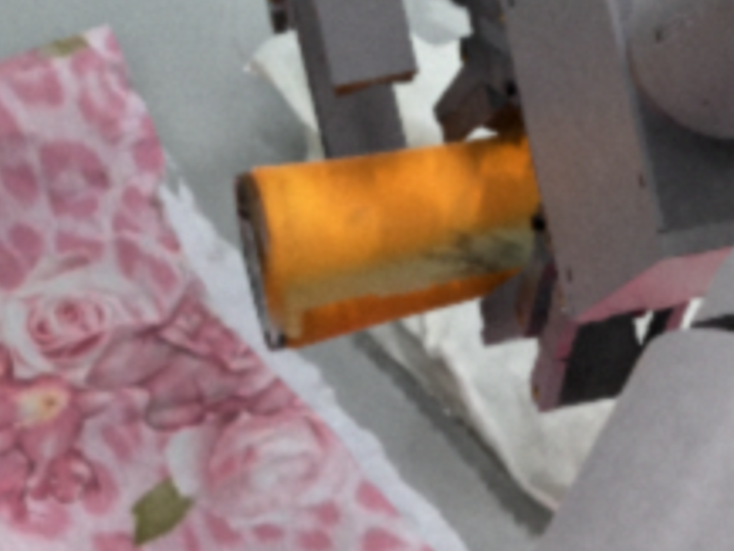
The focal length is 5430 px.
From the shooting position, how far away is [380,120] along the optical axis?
1.504m

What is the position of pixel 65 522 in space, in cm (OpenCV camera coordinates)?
(-9.0, 7.4, 162.8)

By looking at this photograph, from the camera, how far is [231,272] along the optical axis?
5.560 feet

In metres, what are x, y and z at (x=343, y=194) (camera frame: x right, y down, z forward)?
(-0.006, -0.021, 1.434)

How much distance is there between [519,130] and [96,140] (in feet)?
1.017

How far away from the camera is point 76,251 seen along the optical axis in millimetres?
1704

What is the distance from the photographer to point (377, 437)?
1642mm

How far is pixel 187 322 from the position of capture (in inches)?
66.11

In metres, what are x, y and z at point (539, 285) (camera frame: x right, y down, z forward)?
(0.044, 0.003, 1.373)

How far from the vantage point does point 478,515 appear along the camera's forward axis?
5.311 feet

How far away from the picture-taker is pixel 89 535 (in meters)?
1.624

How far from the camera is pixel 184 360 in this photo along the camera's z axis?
65.67 inches

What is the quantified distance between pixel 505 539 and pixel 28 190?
0.704ft

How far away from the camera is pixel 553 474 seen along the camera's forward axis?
159.9cm
